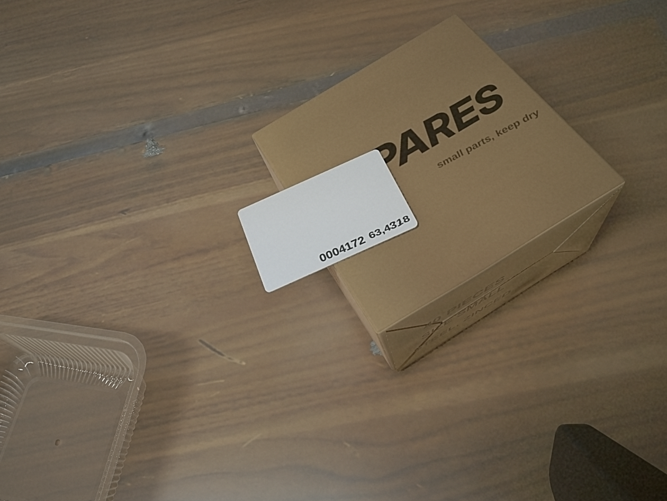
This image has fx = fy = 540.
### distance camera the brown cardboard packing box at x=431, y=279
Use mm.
272 mm

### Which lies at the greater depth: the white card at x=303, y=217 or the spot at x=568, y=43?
the spot at x=568, y=43

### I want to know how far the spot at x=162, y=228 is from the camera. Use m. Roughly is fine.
0.41 m

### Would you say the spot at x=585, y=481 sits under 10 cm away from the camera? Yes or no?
yes

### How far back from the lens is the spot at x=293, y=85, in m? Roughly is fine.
0.45 m

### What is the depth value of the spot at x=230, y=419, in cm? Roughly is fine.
34 cm

